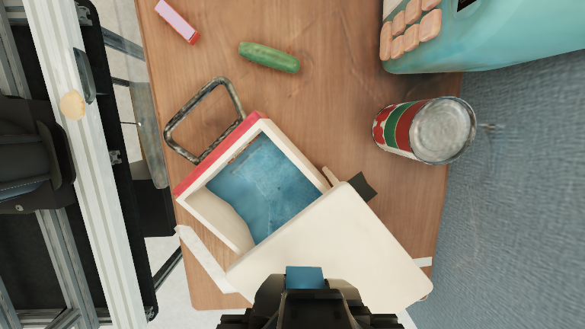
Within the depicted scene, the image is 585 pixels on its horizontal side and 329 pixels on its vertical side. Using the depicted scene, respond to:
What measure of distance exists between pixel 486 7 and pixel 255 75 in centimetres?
20.5

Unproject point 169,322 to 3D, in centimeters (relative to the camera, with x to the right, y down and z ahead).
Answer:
(-74.6, 95.8, 115.5)

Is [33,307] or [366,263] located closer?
[366,263]

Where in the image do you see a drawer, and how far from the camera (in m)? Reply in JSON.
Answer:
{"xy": [225, 151], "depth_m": 0.174}

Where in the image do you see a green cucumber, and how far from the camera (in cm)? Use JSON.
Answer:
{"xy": [273, 59], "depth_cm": 21.6}

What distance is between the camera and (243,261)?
0.179 metres

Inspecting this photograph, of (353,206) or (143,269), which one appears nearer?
(353,206)

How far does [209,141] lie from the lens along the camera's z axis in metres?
0.255

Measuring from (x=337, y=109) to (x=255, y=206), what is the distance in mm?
162

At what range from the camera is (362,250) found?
17.9 centimetres

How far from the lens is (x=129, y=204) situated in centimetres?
30.8

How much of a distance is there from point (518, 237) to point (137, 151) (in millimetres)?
1226

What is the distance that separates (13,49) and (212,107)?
0.249 metres

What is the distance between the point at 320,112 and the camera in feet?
0.820

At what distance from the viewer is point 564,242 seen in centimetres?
16.2

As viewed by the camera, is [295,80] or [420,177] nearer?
[295,80]

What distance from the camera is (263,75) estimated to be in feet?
0.782

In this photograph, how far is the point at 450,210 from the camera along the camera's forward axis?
276 millimetres

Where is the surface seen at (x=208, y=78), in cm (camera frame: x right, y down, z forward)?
(-10.5, -10.8, 23.7)
